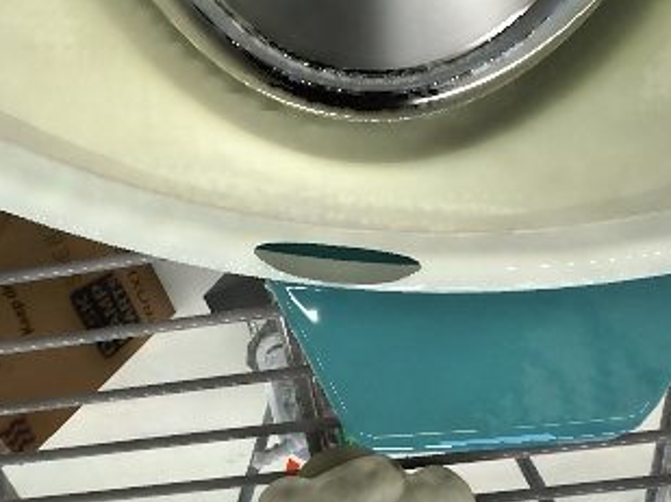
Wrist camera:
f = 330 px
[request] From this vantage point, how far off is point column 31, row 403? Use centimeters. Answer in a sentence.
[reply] From the viewpoint of this photo, point column 31, row 403 is 10 cm away.
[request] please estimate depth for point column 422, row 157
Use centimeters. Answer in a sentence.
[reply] In camera coordinates, point column 422, row 157 has a depth of 7 cm.
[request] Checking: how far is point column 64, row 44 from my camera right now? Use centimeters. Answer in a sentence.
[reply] Measured from the camera, point column 64, row 44 is 4 cm away.
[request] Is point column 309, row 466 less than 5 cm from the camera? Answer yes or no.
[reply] No
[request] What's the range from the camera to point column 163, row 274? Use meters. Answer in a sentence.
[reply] The distance from the camera to point column 163, row 274 is 0.88 m.
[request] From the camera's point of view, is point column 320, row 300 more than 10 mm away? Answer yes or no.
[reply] Yes
